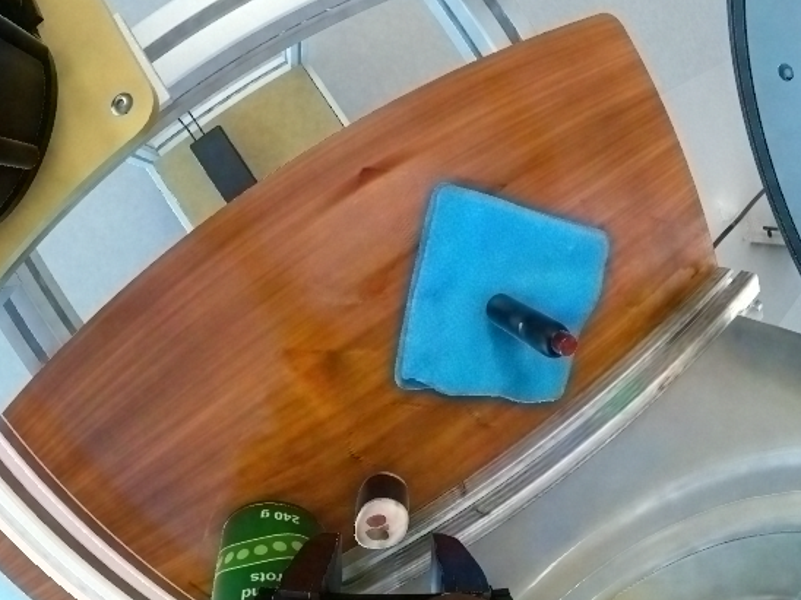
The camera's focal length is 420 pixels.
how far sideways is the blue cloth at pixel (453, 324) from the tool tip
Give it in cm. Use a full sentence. The left/right displacement of the blue cloth relative to the tool tip is 3.4 cm right.
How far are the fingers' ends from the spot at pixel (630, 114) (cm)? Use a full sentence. The spot at pixel (630, 114) sits 28.4 cm from the gripper's fingertips.
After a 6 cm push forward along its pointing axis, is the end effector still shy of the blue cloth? Nope.
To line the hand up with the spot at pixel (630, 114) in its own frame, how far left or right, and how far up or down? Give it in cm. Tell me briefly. Go 15.1 cm right and 23.9 cm up.
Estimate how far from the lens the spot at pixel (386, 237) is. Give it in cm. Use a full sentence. Relative to the camera, the spot at pixel (386, 237) sits at a depth of 19.7 cm.
